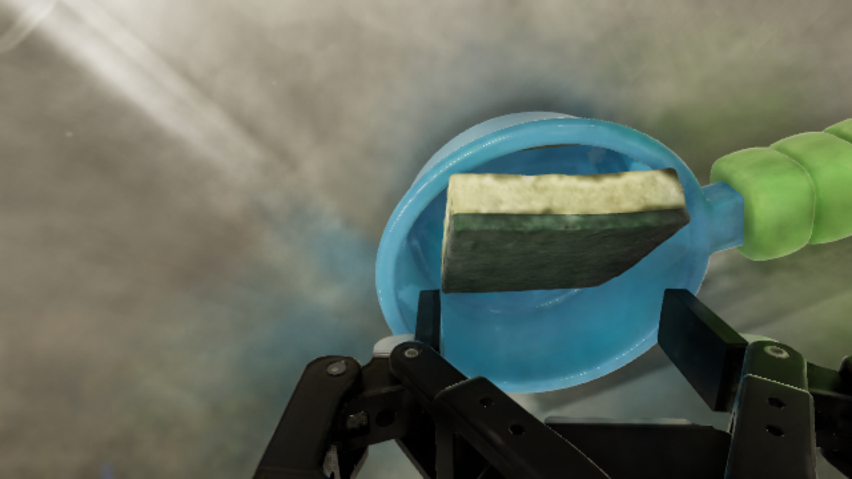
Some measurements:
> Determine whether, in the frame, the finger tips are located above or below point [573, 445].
Above.
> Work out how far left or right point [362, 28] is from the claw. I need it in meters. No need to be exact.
Left 0.07 metres.
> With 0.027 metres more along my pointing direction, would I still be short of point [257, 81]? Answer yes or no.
No.
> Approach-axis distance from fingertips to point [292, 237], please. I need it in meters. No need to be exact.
0.02 metres.
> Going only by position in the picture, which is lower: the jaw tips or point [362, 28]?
The jaw tips.
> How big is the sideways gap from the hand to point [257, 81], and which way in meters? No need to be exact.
Left 0.11 metres.
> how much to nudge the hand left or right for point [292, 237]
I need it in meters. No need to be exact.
Left 0.10 metres.
